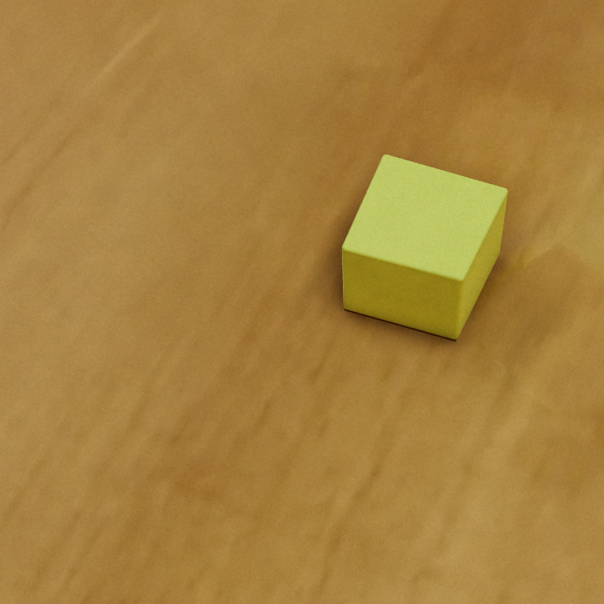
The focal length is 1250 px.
Distance, the yellow block at (397, 263) to the spot at (528, 508)?
~0.066 m
quick q: the yellow block at (397, 263) under 0.1 m from the cam?
no
Estimate how far from the lens the spot at (307, 510) is.
~0.299 m
What's the distance between the spot at (573, 6) and the spot at (576, 191)?
~0.069 m
